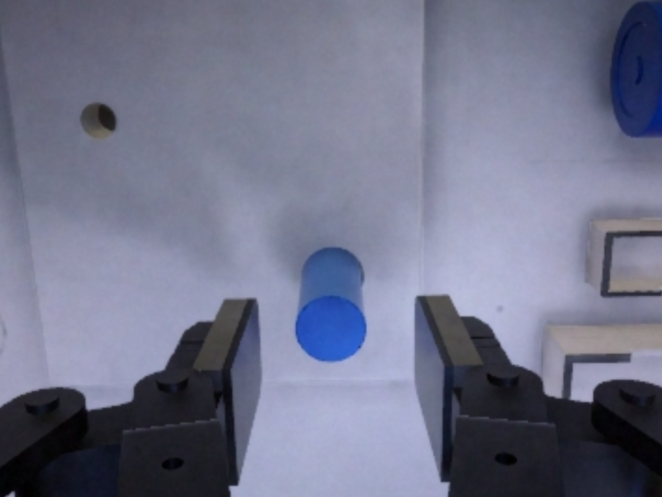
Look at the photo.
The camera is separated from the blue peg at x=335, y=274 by 18 cm.
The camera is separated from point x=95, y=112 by 20 cm.
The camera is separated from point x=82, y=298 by 20 cm.
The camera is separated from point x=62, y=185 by 19 cm.
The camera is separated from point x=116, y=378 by 21 cm.
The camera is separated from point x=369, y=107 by 18 cm.
